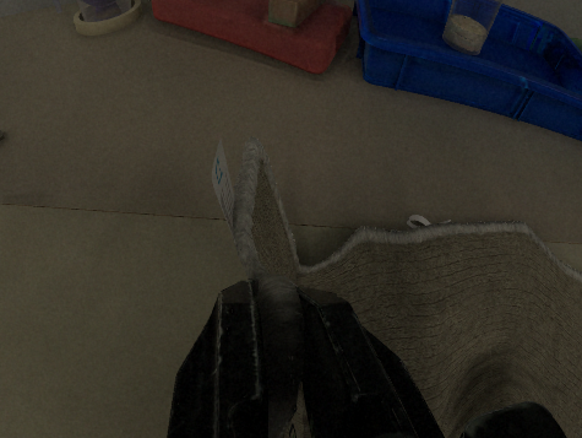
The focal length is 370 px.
What's the z-distance of the red flat block located at (311, 42) from the camera (inches)? ~13 inches.
am i right that the tan wooden block located at (304, 0) is further from camera than the spot at pixel (21, 296)
(Y/N) Y.
Estimate how far from the lens the blue plastic bin located at (531, 49) is. I need it in inches. ~19 inches.
Which is nearest the camera out of the spot at pixel (275, 39) and the spot at pixel (457, 405)? The spot at pixel (457, 405).
depth check: the spot at pixel (347, 219) vs the spot at pixel (322, 342), which is farther The spot at pixel (347, 219).
Let me know the depth of the spot at pixel (36, 342). I need it in inches. ~8 inches.
